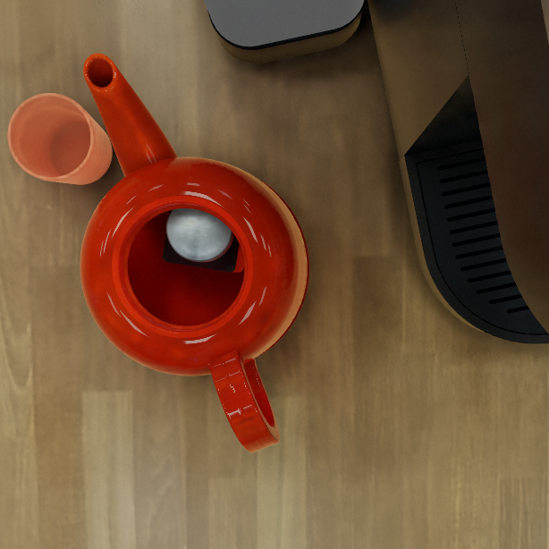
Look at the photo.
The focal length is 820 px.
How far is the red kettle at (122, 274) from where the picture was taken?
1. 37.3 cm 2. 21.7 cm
1
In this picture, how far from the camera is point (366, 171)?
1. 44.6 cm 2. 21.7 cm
1
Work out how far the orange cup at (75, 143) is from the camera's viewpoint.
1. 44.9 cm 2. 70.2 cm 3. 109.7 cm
1
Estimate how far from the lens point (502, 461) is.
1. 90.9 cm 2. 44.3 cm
2
